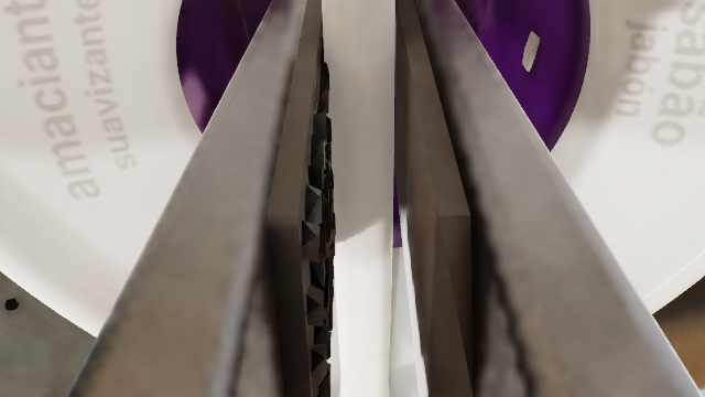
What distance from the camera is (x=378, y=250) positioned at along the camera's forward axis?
8.2 centimetres

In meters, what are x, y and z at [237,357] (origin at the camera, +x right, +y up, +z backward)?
(-0.006, -0.008, -0.033)

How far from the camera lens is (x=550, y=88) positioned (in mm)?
113

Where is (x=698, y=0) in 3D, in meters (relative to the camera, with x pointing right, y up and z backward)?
(0.045, 0.026, -0.090)

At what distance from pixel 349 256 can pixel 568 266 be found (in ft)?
0.15

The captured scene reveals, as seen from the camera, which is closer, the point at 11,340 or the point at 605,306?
the point at 605,306

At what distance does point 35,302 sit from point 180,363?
415 millimetres

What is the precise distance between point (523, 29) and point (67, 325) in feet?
1.14

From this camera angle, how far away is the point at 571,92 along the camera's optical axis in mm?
107

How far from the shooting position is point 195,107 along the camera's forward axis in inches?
4.75

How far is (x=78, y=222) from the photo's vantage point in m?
0.11

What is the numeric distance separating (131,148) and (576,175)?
0.07 meters

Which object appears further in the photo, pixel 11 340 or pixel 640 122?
pixel 11 340

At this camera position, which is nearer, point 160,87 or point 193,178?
point 193,178

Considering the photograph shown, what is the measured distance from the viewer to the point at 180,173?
107 millimetres

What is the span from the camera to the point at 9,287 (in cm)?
41.1

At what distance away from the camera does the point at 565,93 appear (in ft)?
0.35

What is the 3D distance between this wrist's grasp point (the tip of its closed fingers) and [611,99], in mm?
38

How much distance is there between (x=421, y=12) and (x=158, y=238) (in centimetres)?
4.9

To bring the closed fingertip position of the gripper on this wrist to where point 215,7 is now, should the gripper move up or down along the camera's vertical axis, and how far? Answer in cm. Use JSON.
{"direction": "up", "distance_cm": 2.3}

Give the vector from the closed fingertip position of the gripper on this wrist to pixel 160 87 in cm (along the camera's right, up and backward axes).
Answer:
(-2.9, 0.1, -0.9)

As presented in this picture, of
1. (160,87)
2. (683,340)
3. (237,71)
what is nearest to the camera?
(237,71)

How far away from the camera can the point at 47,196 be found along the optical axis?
10.3 centimetres

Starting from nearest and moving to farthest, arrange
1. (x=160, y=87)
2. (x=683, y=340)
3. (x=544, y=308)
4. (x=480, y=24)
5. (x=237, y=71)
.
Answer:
1. (x=544, y=308)
2. (x=237, y=71)
3. (x=160, y=87)
4. (x=480, y=24)
5. (x=683, y=340)

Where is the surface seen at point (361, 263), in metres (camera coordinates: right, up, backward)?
(0.001, -0.008, -0.083)

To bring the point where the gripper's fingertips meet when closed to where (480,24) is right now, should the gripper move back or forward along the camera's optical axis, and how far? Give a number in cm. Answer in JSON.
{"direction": "forward", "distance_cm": 5.1}
